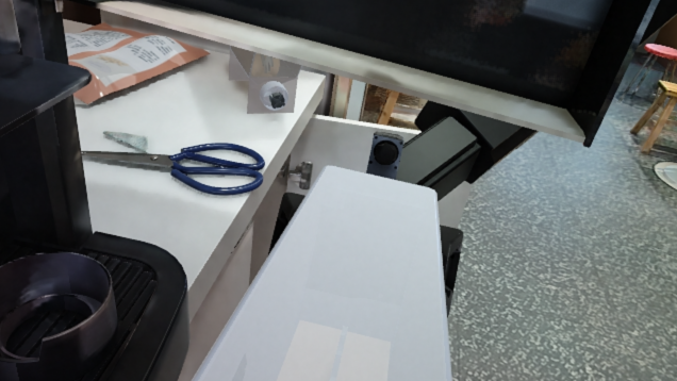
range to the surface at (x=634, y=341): 1.775 meters
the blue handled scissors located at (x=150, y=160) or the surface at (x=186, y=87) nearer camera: The blue handled scissors located at (x=150, y=160)
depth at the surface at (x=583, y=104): 0.244 meters
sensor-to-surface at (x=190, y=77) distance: 0.804 meters
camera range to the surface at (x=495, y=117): 0.243 meters
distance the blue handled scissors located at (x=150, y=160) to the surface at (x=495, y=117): 0.436 meters
